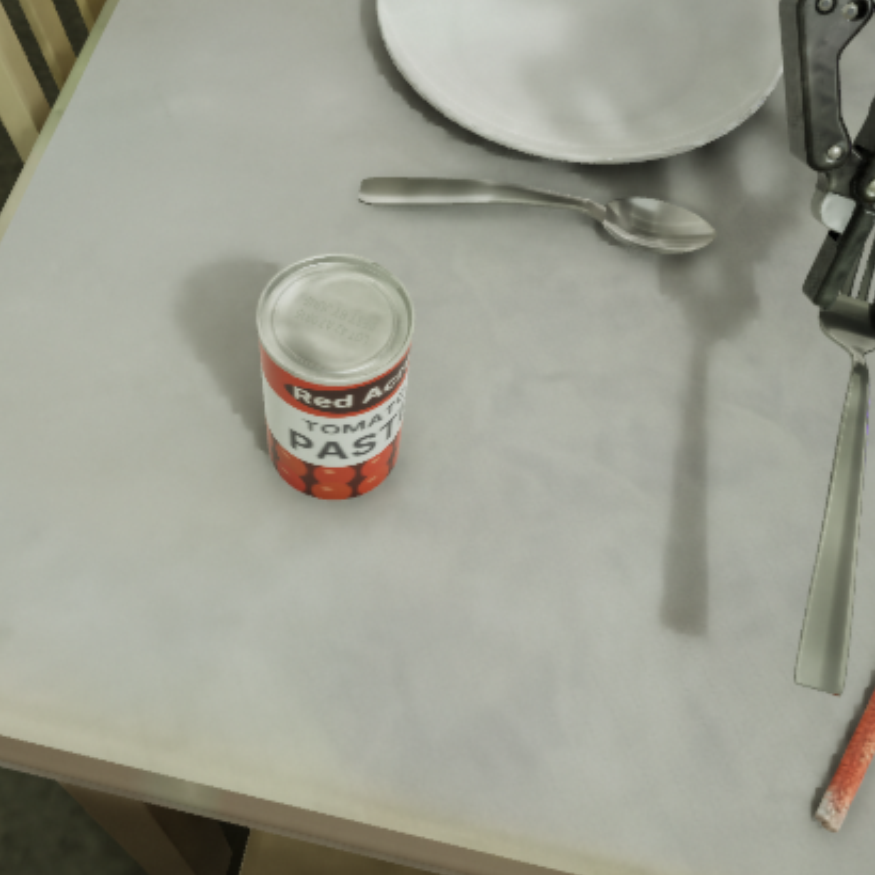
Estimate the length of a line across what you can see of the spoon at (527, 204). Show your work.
True size ≈ 16.3 cm
Opposite edges: (367, 177), (716, 236)
Apparent size = √((716 - 367)² + (236 - 177)²) = 354 px
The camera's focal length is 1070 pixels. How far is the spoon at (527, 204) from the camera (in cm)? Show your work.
Distance = focal length · true size / apparent size = 1070 · 16.3 / 354 = 49.3 cm
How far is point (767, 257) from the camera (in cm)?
49.1
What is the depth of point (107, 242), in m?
0.483
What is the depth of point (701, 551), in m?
0.422
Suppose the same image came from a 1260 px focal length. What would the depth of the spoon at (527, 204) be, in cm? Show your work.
Distance = focal length · true size / apparent size = 1260 · 16.3 / 354 = 58.0 cm
